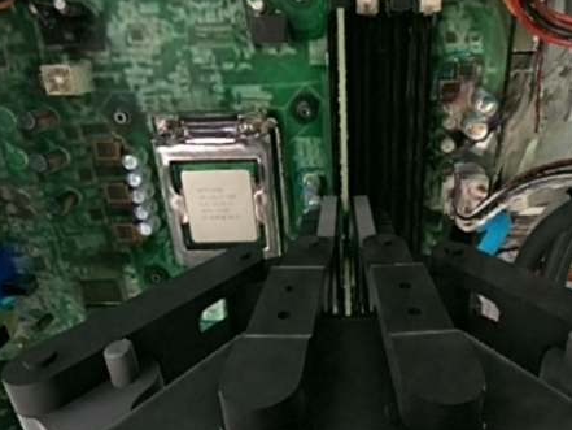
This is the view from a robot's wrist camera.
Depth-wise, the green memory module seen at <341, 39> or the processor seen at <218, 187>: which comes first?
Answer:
green memory module
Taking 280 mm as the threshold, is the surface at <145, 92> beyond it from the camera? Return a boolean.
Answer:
false
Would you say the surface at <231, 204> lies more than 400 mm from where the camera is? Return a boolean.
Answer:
false
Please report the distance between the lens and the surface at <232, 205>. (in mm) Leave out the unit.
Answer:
185
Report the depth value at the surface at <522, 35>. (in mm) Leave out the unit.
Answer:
159
